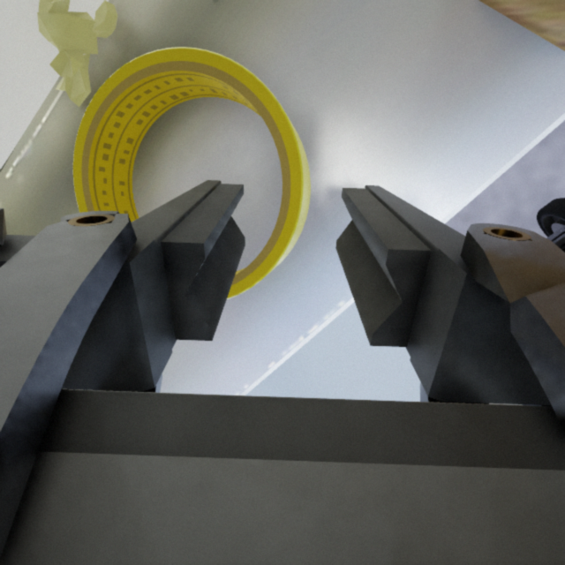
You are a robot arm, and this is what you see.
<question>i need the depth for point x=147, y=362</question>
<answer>53 mm or so.</answer>
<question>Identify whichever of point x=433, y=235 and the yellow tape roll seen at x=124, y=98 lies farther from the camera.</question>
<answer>That would be the yellow tape roll seen at x=124, y=98.</answer>
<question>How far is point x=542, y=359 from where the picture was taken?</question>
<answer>It's about 26 mm away.</answer>
